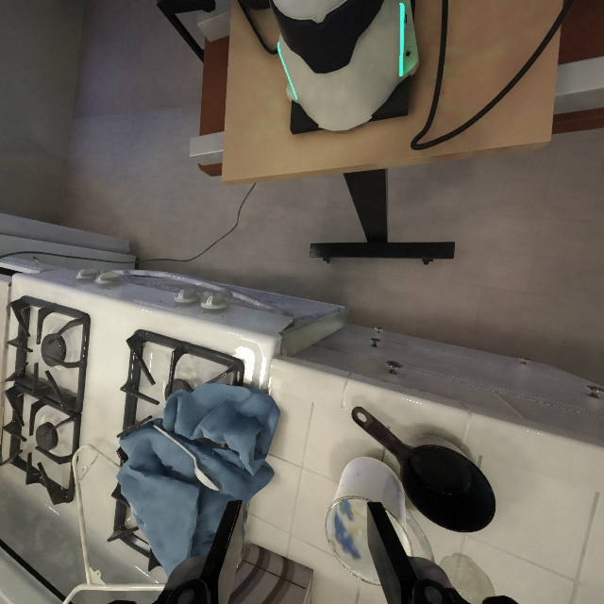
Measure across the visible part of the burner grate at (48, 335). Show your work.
Actual span ≈ 23.1 cm
Opposite edges: (43, 396), (51, 302)
Apparent span = √((51 − 43)² + (396 − 302)²) = 94 px
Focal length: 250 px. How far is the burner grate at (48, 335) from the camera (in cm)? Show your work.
Depth = focal length × actual span ÷ apparent span = 250 × 23.1 ÷ 94 = 61.4 cm
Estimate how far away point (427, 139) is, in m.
0.34
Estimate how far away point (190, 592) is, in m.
0.08
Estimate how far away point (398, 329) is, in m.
1.20
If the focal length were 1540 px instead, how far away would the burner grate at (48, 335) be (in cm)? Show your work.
Depth = focal length × actual span ÷ apparent span = 1540 × 23.1 ÷ 94 = 378.4 cm
